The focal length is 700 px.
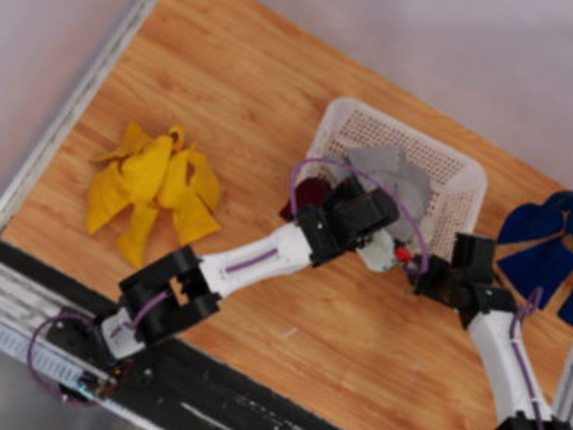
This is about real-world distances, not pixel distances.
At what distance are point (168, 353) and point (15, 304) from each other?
11.22 inches

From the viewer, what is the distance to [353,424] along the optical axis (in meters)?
1.318

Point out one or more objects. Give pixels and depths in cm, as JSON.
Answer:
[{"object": "blue hat", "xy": [549, 270], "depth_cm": 130.7}, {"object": "yellow hat", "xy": [103, 202], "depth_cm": 122.7}]

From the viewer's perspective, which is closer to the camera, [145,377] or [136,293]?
[136,293]

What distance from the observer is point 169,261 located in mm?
843

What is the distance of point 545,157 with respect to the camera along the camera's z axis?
1538mm

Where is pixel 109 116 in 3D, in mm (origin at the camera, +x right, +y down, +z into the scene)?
(-344, -190, 1341)

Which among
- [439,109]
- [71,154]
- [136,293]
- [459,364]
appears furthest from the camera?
[439,109]

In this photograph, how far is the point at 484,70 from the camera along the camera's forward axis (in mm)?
1382

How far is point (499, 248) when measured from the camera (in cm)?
148.8

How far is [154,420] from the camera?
1.215 meters

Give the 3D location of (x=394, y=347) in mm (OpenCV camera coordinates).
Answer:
(210, 261, 1381)

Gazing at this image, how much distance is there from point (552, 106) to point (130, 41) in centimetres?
85.1

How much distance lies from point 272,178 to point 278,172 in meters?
0.019

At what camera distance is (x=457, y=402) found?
1388mm

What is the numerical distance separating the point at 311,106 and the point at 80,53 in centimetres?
47.6

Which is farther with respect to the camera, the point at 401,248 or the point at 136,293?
the point at 401,248

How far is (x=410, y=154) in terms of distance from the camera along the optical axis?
1440 millimetres
